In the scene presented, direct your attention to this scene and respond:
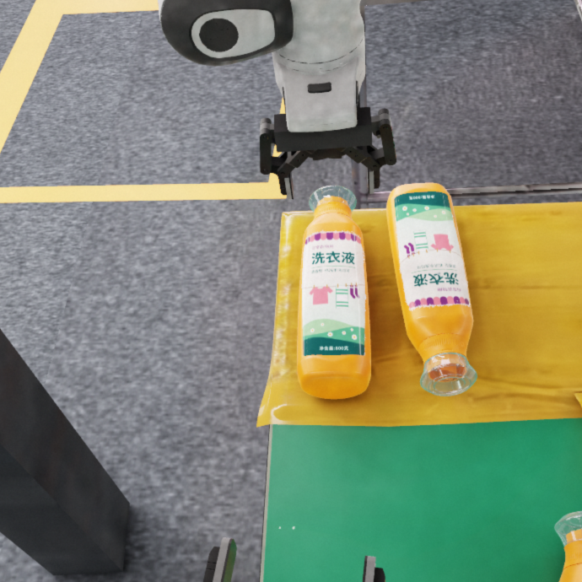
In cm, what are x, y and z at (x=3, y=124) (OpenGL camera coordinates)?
(-87.8, 50.9, -235.3)

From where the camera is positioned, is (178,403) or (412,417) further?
(178,403)

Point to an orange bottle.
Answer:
(332,309)

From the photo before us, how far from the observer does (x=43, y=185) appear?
7.145 ft

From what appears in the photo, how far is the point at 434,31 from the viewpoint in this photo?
241.7 centimetres

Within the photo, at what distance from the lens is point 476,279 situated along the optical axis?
0.98m

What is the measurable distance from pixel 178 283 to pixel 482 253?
1.06 meters

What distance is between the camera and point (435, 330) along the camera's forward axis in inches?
34.08

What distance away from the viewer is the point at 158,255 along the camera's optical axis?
198.5 centimetres

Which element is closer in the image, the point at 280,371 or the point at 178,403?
the point at 280,371

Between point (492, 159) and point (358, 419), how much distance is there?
4.484ft

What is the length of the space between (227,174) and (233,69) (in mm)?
455

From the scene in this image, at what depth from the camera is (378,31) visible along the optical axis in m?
2.44

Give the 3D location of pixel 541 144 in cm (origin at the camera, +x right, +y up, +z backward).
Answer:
(68.4, 39.9, -208.5)

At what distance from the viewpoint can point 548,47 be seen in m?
2.32

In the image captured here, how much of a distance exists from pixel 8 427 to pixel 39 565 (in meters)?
0.61

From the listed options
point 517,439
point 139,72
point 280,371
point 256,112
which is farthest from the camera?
point 139,72

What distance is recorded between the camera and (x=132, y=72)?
8.009 ft
